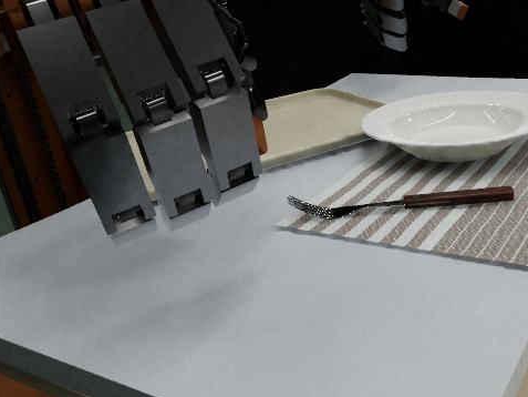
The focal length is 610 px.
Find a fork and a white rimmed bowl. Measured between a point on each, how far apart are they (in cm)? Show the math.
Fork: at (448, 197), depth ~ 54.3 cm
White rimmed bowl: at (499, 124), depth ~ 71.6 cm
Gap in the image plane ~ 12.3 cm
Depth gap = 71.6 - 54.3 = 17.3 cm
Total distance = sqrt(gap in the image plane**2 + depth gap**2) = sqrt(12.3**2 + 17.3**2) = 21.2 cm
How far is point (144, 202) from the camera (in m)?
0.373
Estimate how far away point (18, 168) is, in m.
1.014
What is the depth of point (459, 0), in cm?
111.1
